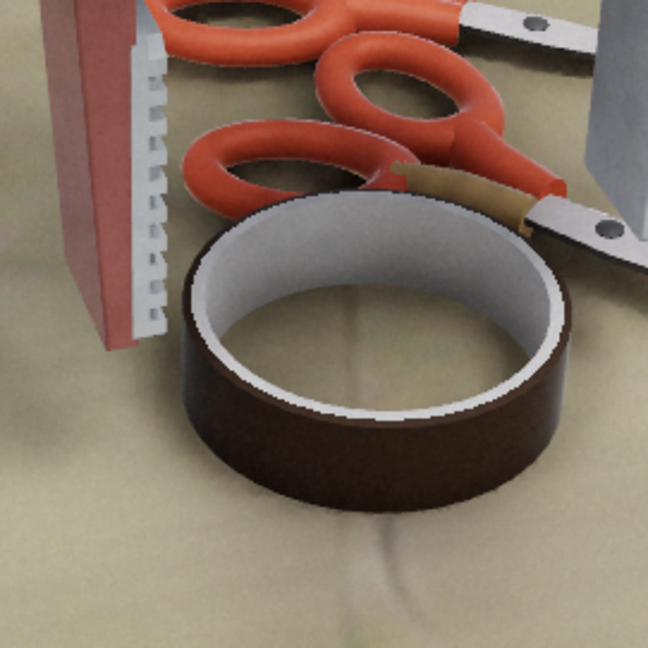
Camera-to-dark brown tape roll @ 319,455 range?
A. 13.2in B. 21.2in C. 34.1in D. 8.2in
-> A.
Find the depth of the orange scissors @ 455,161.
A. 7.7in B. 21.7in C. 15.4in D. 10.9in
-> C.
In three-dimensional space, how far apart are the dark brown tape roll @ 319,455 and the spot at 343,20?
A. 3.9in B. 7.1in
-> A.
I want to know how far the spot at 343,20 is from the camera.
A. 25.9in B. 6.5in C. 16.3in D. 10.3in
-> C.
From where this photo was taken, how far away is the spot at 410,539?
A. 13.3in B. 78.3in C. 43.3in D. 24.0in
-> A.
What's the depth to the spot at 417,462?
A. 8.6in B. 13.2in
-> B.
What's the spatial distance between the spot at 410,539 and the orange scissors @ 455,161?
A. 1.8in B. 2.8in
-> B.
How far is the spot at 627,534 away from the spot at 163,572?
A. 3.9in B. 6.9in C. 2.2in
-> C.
